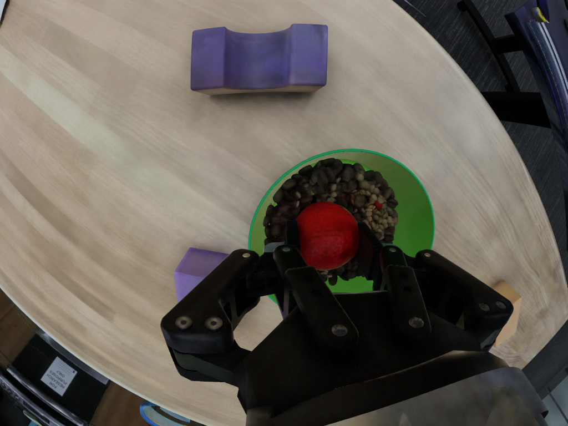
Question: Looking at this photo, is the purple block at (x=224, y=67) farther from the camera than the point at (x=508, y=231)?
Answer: no

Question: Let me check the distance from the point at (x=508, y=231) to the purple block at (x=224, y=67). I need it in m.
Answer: 0.30

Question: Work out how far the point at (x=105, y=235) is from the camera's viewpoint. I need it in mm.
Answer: 201

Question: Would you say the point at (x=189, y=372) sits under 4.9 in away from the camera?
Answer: yes

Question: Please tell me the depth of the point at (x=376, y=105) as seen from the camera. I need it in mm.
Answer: 166

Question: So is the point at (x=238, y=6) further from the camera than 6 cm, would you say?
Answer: yes

